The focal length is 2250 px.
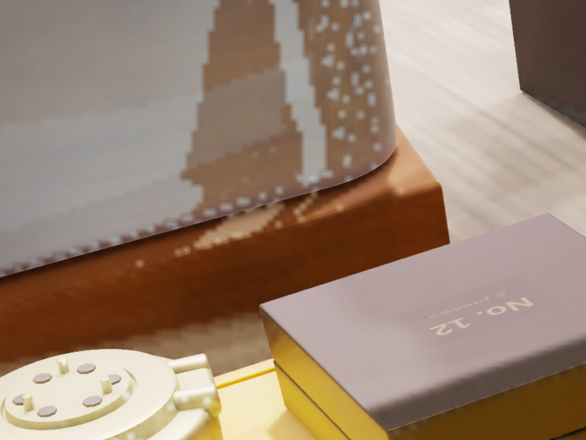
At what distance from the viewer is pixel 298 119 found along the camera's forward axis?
3.205 ft

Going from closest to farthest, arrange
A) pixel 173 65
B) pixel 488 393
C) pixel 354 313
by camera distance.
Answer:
pixel 488 393
pixel 354 313
pixel 173 65

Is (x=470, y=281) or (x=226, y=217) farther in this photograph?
(x=226, y=217)

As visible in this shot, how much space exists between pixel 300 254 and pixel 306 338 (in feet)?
0.692

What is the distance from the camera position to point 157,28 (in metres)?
0.947

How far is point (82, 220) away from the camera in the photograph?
978 millimetres

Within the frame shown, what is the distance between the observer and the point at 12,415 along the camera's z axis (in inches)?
29.09

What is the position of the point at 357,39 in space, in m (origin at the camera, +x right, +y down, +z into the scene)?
(0.028, -0.078, 0.973)

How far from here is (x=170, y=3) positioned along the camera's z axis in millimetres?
943

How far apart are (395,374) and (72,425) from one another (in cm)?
10.6

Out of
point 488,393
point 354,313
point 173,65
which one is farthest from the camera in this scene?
point 173,65

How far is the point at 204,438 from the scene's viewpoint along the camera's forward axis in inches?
28.95

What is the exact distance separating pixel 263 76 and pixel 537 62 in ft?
2.387

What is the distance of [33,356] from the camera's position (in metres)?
0.969

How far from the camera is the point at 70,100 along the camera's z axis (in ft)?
3.127

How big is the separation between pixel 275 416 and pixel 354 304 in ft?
0.183

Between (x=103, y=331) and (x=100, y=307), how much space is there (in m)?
0.011

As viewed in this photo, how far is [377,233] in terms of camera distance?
977 mm

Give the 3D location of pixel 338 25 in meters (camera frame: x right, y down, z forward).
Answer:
(0.019, -0.083, 0.965)

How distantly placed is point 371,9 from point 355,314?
9.37 inches

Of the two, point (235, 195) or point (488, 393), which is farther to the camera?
point (235, 195)

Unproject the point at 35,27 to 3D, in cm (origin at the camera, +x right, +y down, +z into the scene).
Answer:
(-10.7, -8.0, 93.7)
